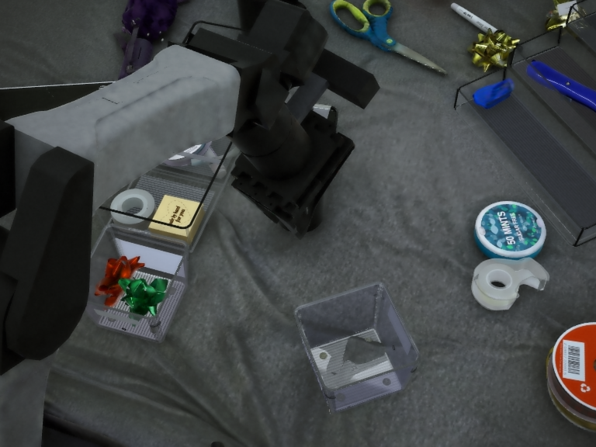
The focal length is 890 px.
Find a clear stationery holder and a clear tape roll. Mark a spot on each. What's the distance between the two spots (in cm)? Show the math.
Clear stationery holder: pixel (381, 313), depth ≈ 93.1 cm
Clear tape roll: pixel (531, 274), depth ≈ 96.7 cm
Offset in the image plane ≈ 17.2 cm
Depth offset = 96.7 - 93.1 = 3.6 cm
Distance = √(offset in the image plane² + depth offset²) = √(17.2² + 3.6²) = 17.6 cm
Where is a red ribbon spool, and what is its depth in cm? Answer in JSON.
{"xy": [586, 355], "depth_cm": 87.9}
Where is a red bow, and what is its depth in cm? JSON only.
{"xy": [127, 271], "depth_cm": 96.7}
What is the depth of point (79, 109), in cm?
55.9
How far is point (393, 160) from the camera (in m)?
1.109
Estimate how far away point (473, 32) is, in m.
1.238
